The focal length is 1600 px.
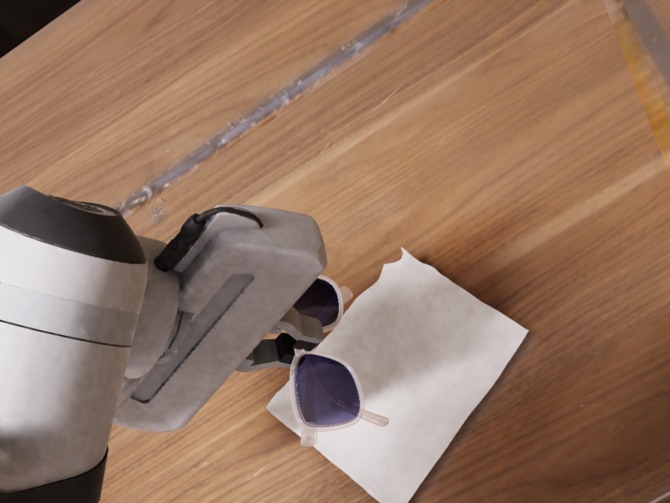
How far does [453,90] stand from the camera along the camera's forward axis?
123.2 cm

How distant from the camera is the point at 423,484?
109.1cm

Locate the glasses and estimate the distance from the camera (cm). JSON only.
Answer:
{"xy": [324, 374], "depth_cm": 104.8}

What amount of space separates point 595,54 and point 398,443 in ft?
1.050

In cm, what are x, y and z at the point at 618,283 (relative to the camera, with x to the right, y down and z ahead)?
(19.1, 2.1, 108.1)

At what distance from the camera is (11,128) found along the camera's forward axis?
1491 mm

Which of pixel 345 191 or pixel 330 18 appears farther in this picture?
pixel 330 18

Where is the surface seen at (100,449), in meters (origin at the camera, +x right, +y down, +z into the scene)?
(-0.127, 0.107, 0.864)

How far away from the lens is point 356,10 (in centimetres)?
132.5

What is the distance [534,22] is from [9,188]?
519 mm

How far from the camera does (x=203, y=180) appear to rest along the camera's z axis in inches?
52.34

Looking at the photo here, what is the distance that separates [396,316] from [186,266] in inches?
9.36

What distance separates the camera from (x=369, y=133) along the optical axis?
4.126ft

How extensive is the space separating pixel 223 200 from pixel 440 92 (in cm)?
20.3

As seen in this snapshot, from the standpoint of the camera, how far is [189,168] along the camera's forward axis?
1344mm

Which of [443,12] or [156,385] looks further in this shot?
[443,12]

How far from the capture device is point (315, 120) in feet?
4.245

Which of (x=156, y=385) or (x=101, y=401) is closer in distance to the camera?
(x=101, y=401)
